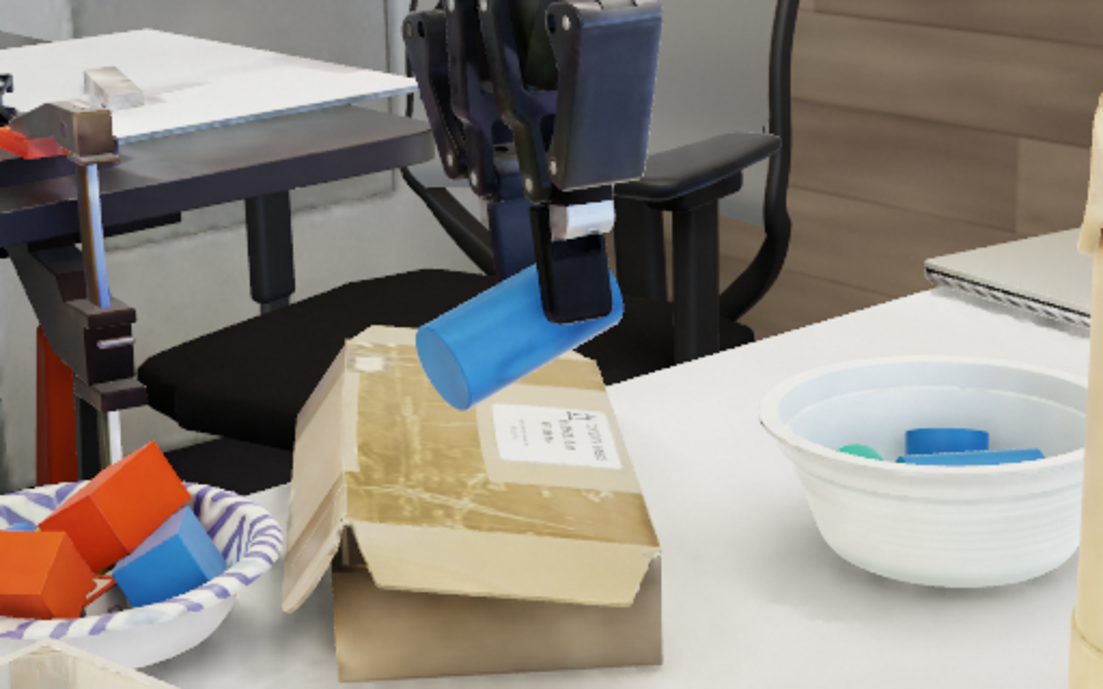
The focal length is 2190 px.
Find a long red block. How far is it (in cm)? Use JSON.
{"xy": [143, 496], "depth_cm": 86.8}
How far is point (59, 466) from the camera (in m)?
1.02
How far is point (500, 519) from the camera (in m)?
0.82
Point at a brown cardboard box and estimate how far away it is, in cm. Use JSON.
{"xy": [421, 554], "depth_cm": 79.1}
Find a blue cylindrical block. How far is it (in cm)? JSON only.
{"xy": [490, 321], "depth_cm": 67.7}
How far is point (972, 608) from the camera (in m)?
0.87
